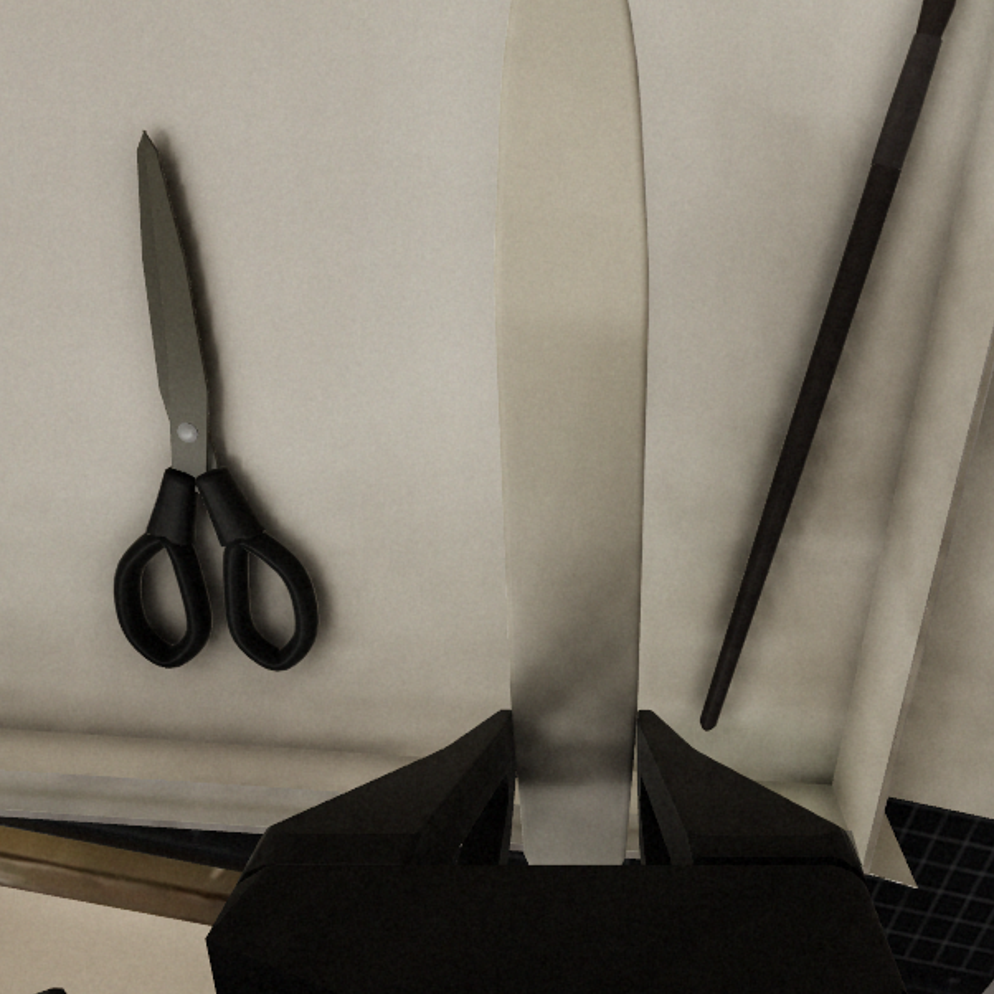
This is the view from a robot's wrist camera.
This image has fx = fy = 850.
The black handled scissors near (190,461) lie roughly 121 mm from the fingertips.
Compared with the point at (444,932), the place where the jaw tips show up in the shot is higher.
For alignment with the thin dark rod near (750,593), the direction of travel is right.
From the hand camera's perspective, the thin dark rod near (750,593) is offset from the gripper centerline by 7 mm up.
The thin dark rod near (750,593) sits 224 mm from the camera.
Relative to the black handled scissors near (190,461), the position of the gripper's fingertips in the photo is lower.
